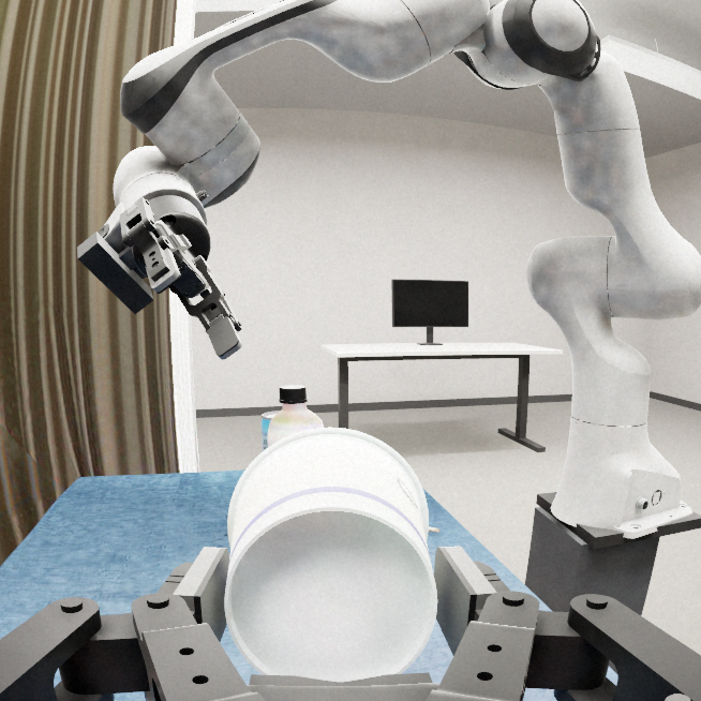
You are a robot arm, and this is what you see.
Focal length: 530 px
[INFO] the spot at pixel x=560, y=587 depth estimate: 0.643 m
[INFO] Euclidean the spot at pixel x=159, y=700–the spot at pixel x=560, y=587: 0.709 m
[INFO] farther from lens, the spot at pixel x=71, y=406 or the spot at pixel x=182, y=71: the spot at pixel x=71, y=406
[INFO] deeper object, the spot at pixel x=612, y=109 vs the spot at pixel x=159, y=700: the spot at pixel x=612, y=109
